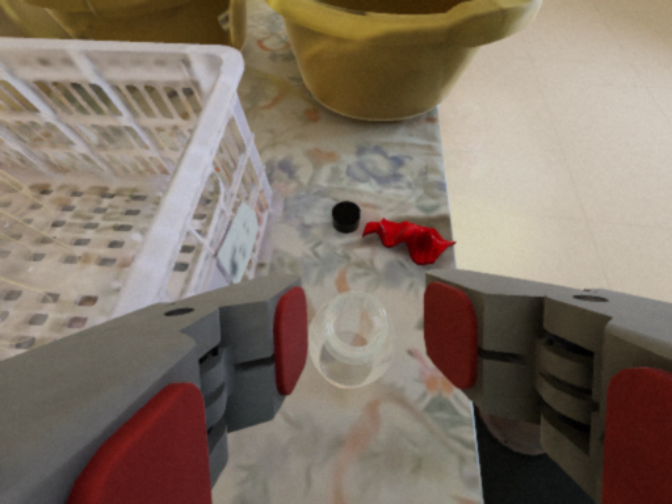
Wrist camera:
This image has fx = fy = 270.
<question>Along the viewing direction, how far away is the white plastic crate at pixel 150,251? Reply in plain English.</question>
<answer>From where the picture was taken, the white plastic crate at pixel 150,251 is about 140 mm away.</answer>
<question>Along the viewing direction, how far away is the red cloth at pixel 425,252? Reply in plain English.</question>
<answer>From where the picture was taken, the red cloth at pixel 425,252 is about 310 mm away.</answer>
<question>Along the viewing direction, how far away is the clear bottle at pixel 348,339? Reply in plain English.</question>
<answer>From where the picture was taken, the clear bottle at pixel 348,339 is about 282 mm away.</answer>
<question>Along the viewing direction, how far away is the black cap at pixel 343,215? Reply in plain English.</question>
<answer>From where the picture was taken, the black cap at pixel 343,215 is about 327 mm away.</answer>
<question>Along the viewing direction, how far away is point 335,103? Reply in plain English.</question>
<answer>From where the picture was taken, point 335,103 is about 410 mm away.</answer>
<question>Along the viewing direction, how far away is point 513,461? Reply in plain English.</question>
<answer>From where the picture was taken, point 513,461 is about 583 mm away.</answer>
